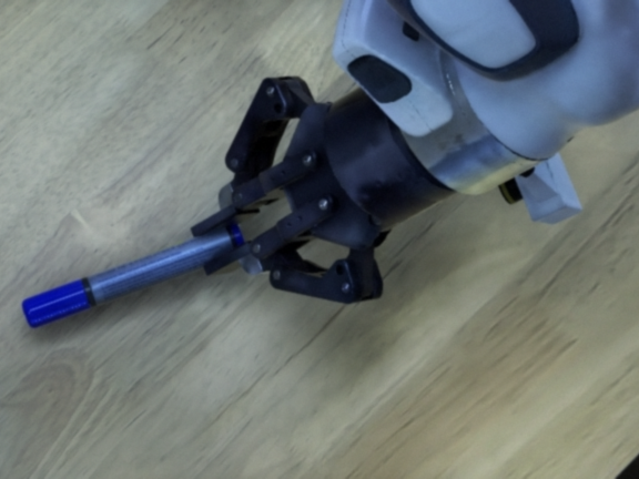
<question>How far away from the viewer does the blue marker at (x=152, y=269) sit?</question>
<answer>Close to 5.3 ft.</answer>
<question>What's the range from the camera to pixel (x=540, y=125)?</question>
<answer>4.8 ft.</answer>
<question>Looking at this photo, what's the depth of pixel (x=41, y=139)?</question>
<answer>About 5.4 ft from the camera.</answer>
